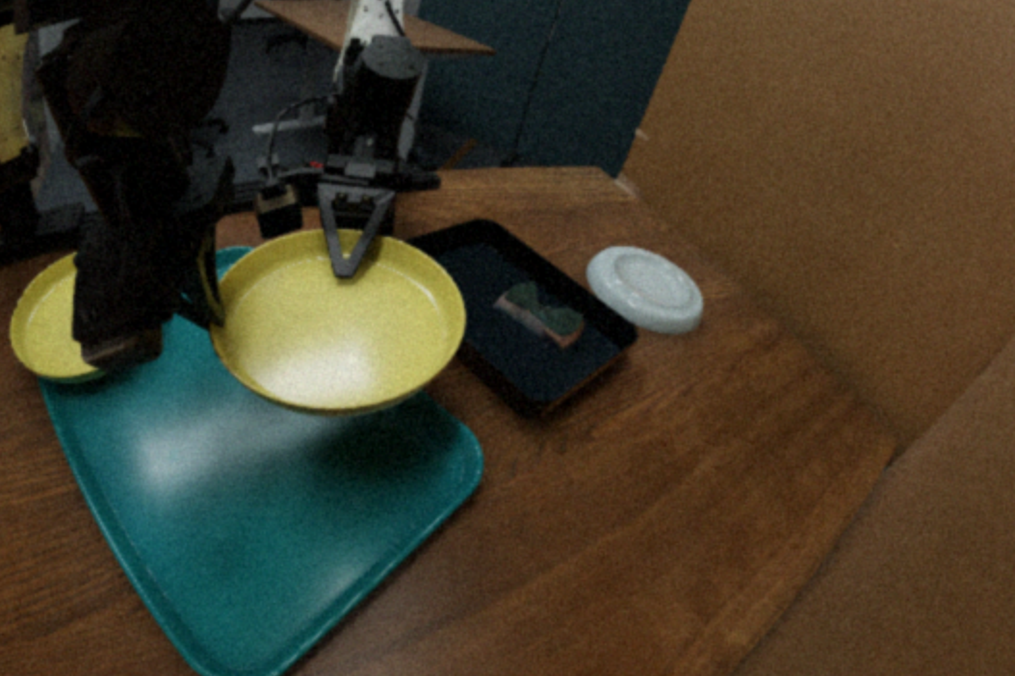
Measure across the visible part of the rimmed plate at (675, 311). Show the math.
Actual span ≈ 17.5 cm
Edge pixels: (599, 253), (697, 326)
Span in pixels = √((697 − 599)² + (326 − 253)²) = 122 px
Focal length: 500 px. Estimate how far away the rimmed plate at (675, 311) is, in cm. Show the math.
Depth = focal length × actual span / span in pixels = 500 × 17.5 / 122 = 71.7 cm
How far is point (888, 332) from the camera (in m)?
0.640
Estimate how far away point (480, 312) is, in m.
0.554
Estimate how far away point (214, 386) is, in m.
0.382
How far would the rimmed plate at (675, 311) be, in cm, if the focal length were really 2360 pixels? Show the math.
Depth = focal length × actual span / span in pixels = 2360 × 17.5 / 122 = 338.5 cm
